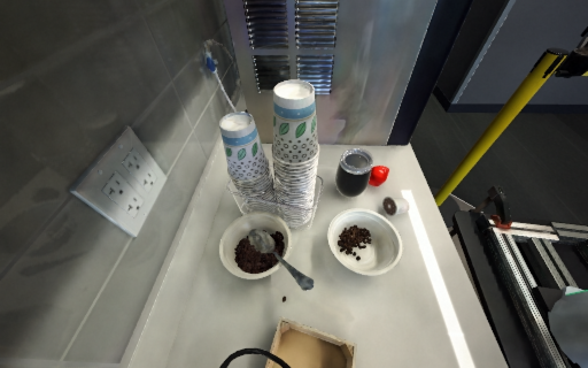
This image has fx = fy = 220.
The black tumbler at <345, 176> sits 54.1 cm from the camera.
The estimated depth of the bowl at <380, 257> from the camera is 49.6 cm.
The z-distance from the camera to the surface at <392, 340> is 40.1 cm.
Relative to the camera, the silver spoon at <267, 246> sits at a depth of 50.3 cm.
